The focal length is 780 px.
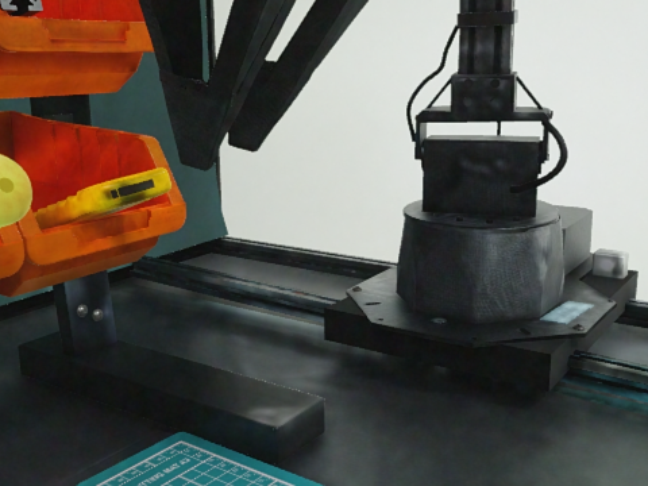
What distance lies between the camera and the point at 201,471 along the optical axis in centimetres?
46.0

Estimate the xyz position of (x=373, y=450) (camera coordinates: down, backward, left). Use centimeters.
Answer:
(13.0, -49.1, -3.1)

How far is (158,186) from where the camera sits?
0.385 metres

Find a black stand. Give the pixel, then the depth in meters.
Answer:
[115, 363], 0.565 meters

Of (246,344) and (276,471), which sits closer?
(276,471)

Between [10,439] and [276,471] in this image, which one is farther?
[10,439]

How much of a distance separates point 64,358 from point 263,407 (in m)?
0.175

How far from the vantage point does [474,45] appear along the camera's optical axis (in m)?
0.598

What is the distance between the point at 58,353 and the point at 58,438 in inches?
3.65

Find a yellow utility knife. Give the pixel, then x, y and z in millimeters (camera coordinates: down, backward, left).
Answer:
(78, 207), at (-18, -385, 121)

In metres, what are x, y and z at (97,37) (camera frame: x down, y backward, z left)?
(-0.101, -0.385, 0.111)

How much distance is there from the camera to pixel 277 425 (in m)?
0.468

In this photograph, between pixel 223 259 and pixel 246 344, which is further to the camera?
pixel 223 259

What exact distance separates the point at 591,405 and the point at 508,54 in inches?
10.37

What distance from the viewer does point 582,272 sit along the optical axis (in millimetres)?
714

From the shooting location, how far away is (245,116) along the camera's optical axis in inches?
11.94

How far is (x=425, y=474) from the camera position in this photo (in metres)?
0.463

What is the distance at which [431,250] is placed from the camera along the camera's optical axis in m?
0.596

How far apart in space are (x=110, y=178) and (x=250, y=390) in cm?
16.5
